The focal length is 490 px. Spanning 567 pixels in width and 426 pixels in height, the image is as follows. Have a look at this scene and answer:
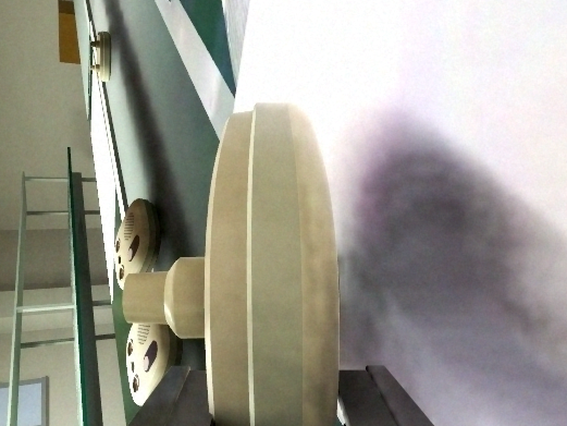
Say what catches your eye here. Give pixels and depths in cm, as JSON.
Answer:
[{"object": "cream rounded-square casing", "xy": [274, 229], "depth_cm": 8.2}]

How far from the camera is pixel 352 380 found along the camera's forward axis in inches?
4.00

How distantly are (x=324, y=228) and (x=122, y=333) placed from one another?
93.0 centimetres

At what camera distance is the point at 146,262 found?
1.931ft

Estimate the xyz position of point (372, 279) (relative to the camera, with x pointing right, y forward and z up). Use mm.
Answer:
(31, 172, -23)

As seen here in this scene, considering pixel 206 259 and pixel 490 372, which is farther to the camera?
pixel 490 372

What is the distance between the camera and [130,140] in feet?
2.764

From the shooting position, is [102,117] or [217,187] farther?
[102,117]

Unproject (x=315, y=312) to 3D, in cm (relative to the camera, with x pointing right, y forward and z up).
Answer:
(0.5, 7.9, -1.6)

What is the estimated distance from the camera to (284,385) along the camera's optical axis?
0.080 meters

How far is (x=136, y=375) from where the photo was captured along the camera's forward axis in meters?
0.527

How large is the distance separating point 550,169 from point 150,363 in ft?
1.532

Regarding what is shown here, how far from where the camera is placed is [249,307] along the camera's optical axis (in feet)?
0.258

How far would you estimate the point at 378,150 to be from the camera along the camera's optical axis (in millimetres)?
169

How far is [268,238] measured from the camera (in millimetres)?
81

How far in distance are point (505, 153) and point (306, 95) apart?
0.358 feet

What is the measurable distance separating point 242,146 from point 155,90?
560 millimetres

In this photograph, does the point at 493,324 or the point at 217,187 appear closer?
the point at 217,187
